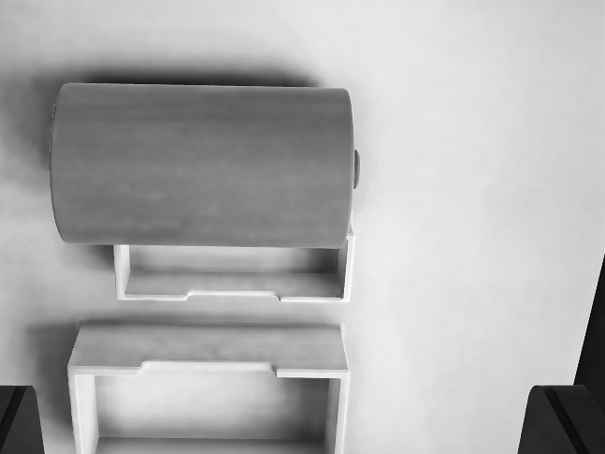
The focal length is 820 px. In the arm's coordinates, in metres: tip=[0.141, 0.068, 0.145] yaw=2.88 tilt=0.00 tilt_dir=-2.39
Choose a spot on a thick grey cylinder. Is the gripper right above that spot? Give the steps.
Thick grey cylinder: pixel (296, 139)
Where the gripper would land: (268, 222)
Offset right in the image ≈ 0.004 m
Offset up in the image ≈ 0.030 m
Image right, in the arm's axes = (cos(yaw), sin(yaw)) = (cos(2.88), sin(2.88)) = (-0.966, 0.259)
Image up, in the arm's axes = (-sin(yaw), cos(yaw)) = (-0.259, -0.966)
Move = offset right × image right + offset up × image up = 0.004 × (-0.966, 0.259) + 0.030 × (-0.259, -0.966) = (-0.012, -0.028) m
New position = tip + move = (0.141, 0.068) + (-0.012, -0.028) = (0.129, 0.040) m
Distance to move = √((-0.012)² + (-0.028)²) = 0.030 m
Lined up (within 0.02 m)? 0.030 ≥ 0.02, so no
